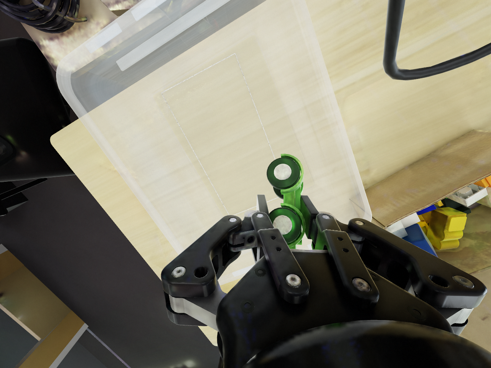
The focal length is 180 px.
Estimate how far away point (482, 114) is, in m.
0.316
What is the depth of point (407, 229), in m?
0.329
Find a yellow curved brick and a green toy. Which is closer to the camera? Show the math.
Yellow curved brick: at (447, 237), depth ≈ 32.0 cm
Green toy: at (287, 174), depth ≈ 16.0 cm
Depths: 16.0 < 32.0
Answer: green toy
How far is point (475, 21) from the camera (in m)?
0.276
